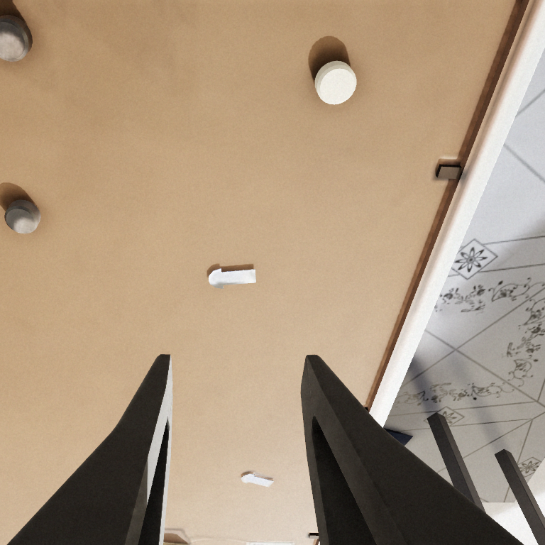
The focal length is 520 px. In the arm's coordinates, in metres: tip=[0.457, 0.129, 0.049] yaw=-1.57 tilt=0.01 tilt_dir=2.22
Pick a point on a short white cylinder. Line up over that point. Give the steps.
Short white cylinder: at (340, 74)
Going straight down, the gripper lands at: (229, 224)
Offset right in the image ~ 0.030 m
Offset up in the image ~ 0.055 m
Image right, in the arm's axes = (cos(yaw), sin(yaw)) = (cos(-1.57), sin(-1.57)) = (0.001, -1.000)
Image up, in the arm's axes = (-sin(yaw), cos(yaw)) = (1.000, 0.001)
Move = offset right * image right + offset up * image up = 0.030 * (0.001, -1.000) + 0.055 * (1.000, 0.001) = (0.055, -0.030) m
New position = tip + move = (0.457, 0.129) + (0.055, -0.030) = (0.512, 0.099) m
Distance to move = sqrt(0.055**2 + (-0.030)**2) = 0.063 m
Lined up to begin with (within 0.02 m)? 0.063 >= 0.02, so no
